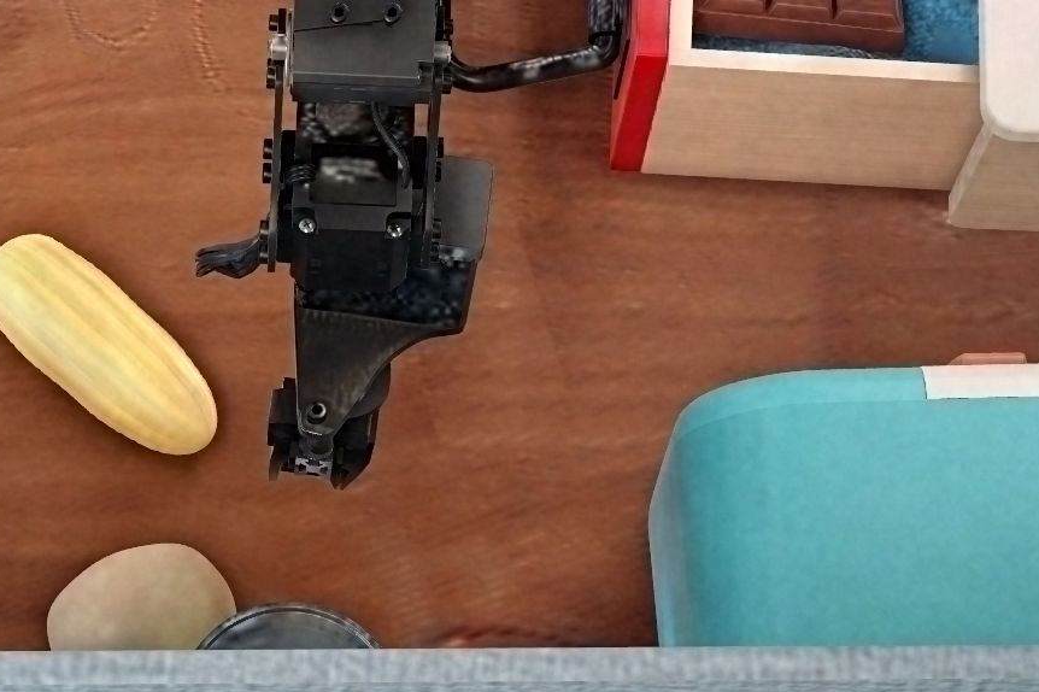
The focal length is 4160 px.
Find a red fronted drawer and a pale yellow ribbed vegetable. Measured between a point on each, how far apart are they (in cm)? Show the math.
Red fronted drawer: pixel (703, 111), depth ≈ 126.3 cm
Pale yellow ribbed vegetable: pixel (144, 406), depth ≈ 125.0 cm
Gap in the image plane ≈ 19.1 cm
Depth gap = 126.3 − 125.0 = 1.3 cm
Distance = √(gap in the image plane² + depth gap²) = √(19.1² + 1.3²) = 19.1 cm
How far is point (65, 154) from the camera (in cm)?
130.6
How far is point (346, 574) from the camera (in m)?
1.266
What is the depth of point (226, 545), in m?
1.268
